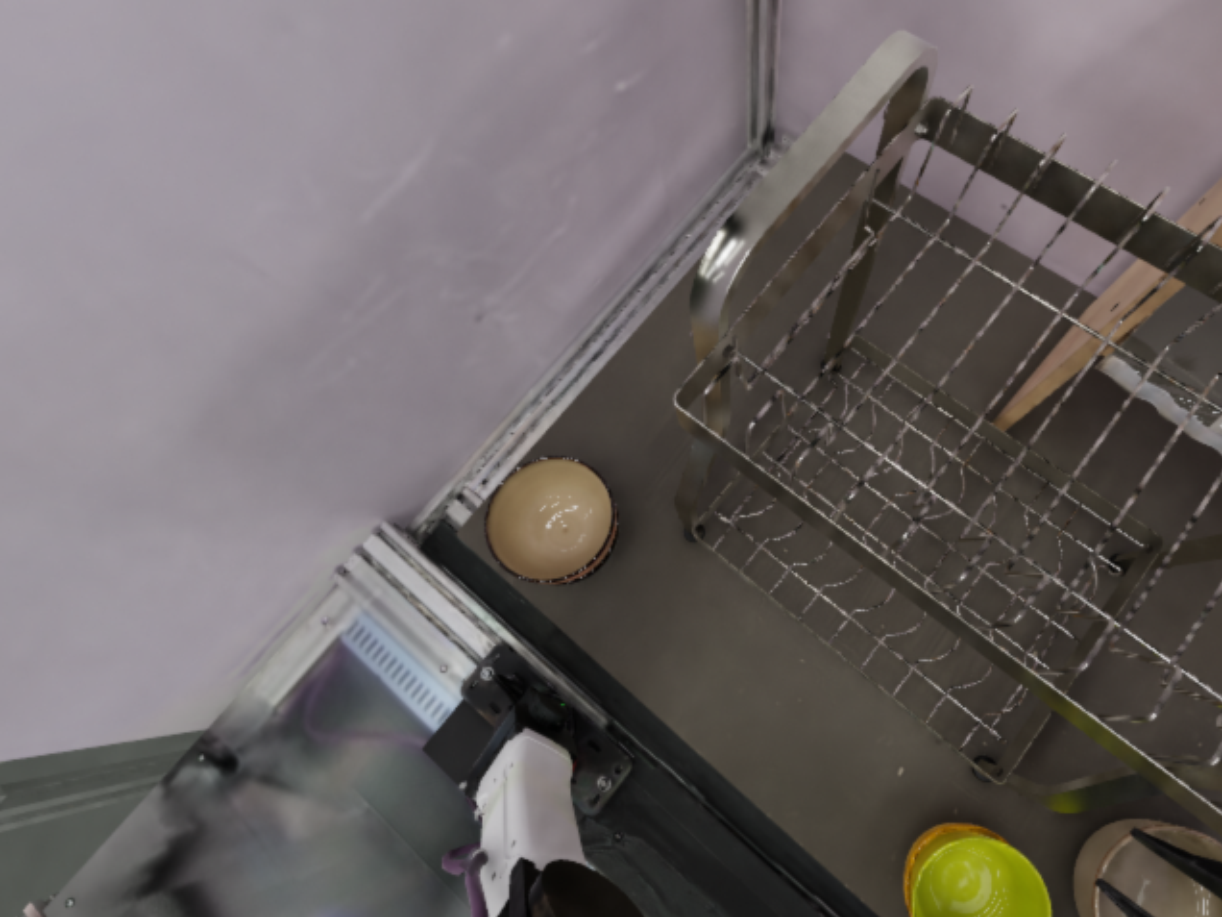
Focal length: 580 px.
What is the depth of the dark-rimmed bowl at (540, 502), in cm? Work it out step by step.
Physical span ≈ 13.5 cm
Edge pixels: (484, 520), (616, 520)
Apparent span = 616 - 484 = 132 px
Depth = focal length × physical span / apparent span = 580 × 13.5 / 132 = 59.3 cm
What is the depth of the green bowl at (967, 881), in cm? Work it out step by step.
Physical span ≈ 11.6 cm
Edge pixels: (910, 904), (1050, 904)
Apparent span = 1050 - 910 = 140 px
Depth = focal length × physical span / apparent span = 580 × 11.6 / 140 = 48.1 cm
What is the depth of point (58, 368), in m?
0.36
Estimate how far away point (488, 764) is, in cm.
47.2
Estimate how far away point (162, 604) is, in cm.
52.0
